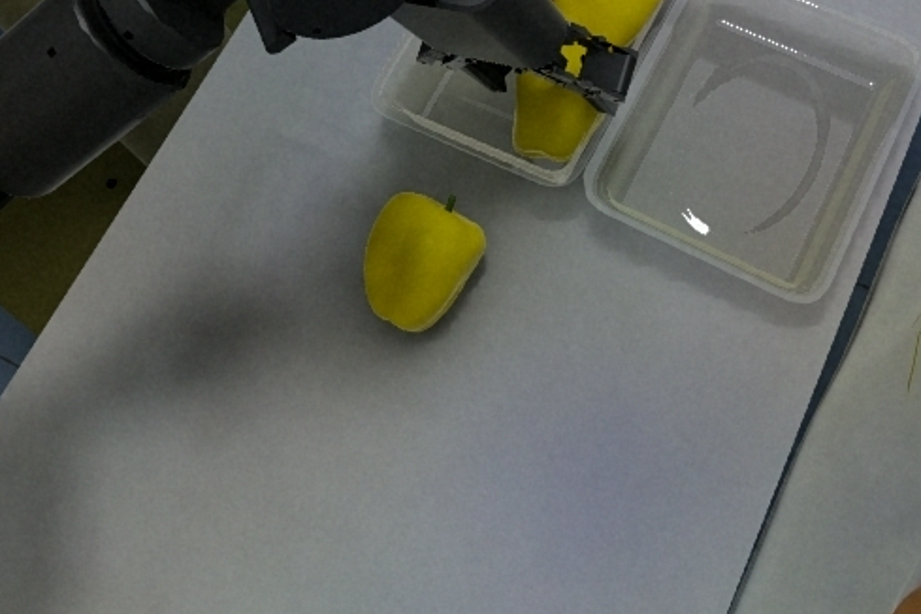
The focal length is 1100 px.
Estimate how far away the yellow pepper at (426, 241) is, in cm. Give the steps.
True span ≈ 9.3 cm
Edges: (380, 316), (454, 196)
Span in the image = sqrt((454 - 380)^2 + (316 - 196)^2) = 141 px
Distance from the camera = focal length * true span / span in the image = 1100 * 9.3 / 141 = 72.6 cm
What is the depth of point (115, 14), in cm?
44.5
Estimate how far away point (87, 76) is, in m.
0.452
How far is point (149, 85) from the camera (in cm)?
46.1
